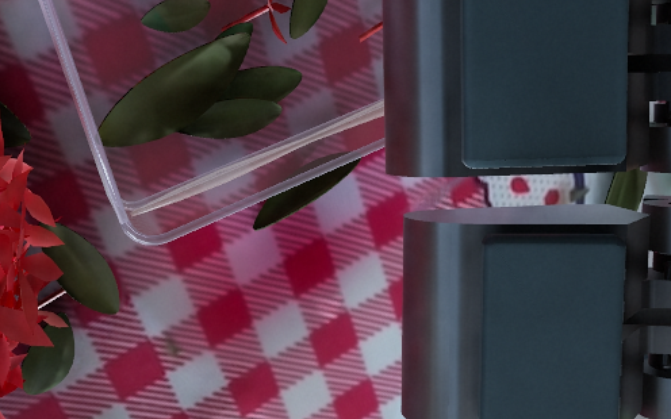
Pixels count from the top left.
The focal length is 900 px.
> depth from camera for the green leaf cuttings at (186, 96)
15.8cm
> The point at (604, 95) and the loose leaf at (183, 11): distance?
8.5cm
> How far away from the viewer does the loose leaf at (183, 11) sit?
15.9cm
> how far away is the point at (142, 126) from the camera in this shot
15.5cm
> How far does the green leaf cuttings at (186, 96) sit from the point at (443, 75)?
6.8cm
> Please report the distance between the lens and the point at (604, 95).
9.9cm
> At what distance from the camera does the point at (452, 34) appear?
10.0cm
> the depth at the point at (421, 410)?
10.5cm
